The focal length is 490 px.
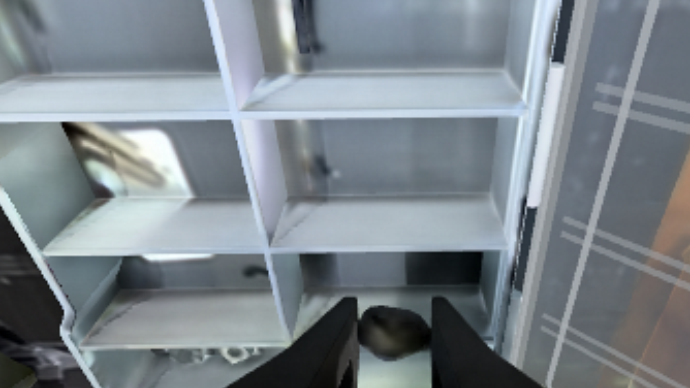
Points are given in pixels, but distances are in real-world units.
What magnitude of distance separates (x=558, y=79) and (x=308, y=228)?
0.203ft

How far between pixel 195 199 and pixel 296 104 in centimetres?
4.9

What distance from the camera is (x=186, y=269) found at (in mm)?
145

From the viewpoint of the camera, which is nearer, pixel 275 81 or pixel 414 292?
pixel 275 81

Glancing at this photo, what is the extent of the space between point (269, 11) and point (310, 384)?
0.08 metres

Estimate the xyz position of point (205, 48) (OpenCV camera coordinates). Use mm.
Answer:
(-28, -30, 112)

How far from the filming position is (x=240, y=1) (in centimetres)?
9.9

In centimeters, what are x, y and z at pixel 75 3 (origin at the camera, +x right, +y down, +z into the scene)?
(-5.2, -3.7, 11.1)

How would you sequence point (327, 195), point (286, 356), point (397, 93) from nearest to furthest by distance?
point (286, 356) → point (397, 93) → point (327, 195)

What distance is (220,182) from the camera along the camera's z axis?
0.13 meters

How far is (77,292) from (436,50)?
0.334 feet

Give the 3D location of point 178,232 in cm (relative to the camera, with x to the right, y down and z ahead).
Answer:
(-3.7, 1.0, 11.8)

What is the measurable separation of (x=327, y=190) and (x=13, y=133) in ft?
0.22

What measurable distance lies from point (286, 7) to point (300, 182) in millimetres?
40

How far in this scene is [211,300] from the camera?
14.3 centimetres

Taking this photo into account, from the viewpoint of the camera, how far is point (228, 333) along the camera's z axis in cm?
13.1

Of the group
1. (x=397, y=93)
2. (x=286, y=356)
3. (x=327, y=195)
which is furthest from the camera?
(x=327, y=195)

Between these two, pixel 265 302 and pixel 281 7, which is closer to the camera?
pixel 281 7

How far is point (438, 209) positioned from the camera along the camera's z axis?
0.387 ft

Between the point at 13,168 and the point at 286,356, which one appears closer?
the point at 286,356

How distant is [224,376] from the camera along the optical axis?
0.16m

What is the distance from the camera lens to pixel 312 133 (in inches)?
4.70

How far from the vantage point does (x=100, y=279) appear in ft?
0.44
